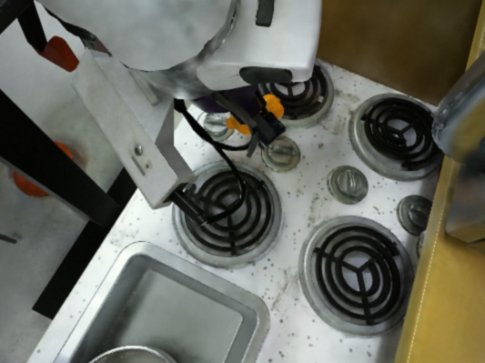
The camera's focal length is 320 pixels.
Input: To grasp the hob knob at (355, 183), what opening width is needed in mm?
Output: 35mm
